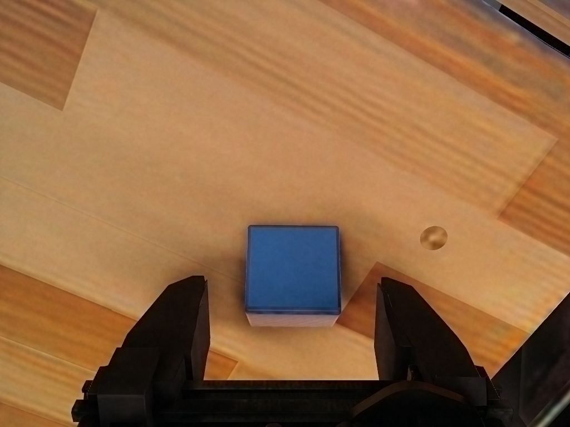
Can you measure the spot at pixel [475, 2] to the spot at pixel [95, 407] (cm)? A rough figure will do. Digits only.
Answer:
14
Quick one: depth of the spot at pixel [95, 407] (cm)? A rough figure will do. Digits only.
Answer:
12
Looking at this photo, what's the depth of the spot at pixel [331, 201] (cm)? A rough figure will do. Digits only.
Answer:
16
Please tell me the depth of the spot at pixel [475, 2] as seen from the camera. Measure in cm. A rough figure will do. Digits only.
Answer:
14
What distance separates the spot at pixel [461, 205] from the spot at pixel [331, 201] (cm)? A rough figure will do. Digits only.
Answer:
4
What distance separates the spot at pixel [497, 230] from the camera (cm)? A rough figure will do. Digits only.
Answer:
17
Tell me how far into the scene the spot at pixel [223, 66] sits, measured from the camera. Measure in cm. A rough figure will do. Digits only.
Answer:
15
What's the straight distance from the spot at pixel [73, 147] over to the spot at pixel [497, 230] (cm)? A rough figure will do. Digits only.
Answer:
13
